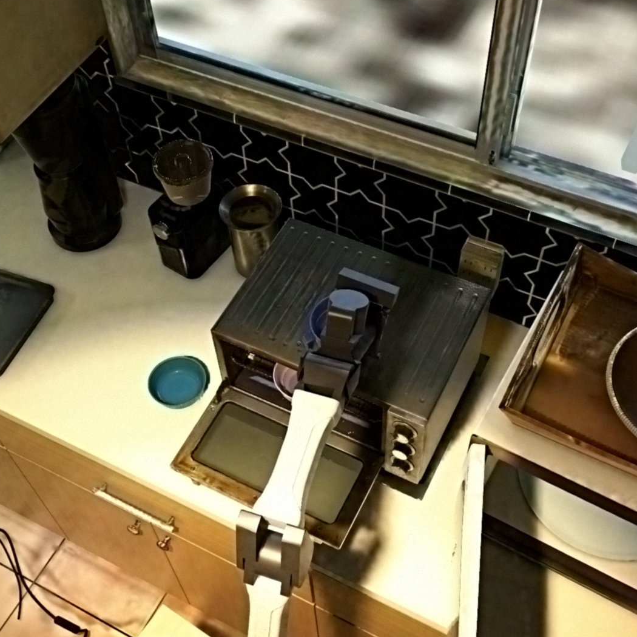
Work out how far the coffee grinder near (185, 230) is from the teal bowl near (179, 385).
A. 1.5 feet
B. 1.0 feet
Answer: B
Is the teal bowl near (179, 385) nearer than 2.5 feet to the camera or not?
A. No
B. Yes
Answer: A
Say the depth of the coffee maker near (77, 149).
A. 10.5 feet
B. 6.0 feet
Answer: B
